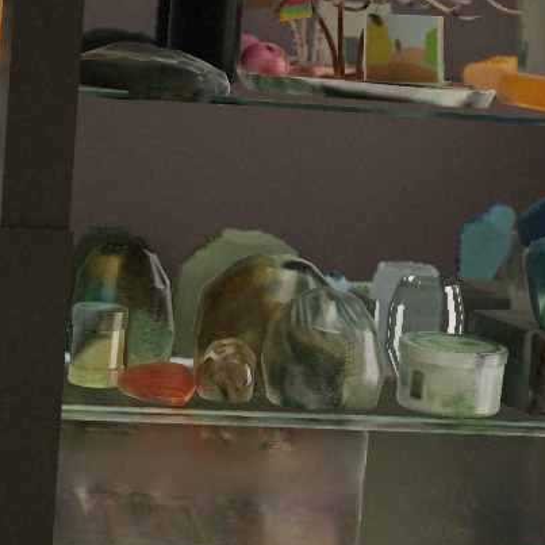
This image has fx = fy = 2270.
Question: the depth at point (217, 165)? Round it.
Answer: Estimated at 207 cm.

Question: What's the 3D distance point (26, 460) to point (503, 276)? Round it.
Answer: They're about 89 cm apart.

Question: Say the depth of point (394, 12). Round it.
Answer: That's 208 cm.

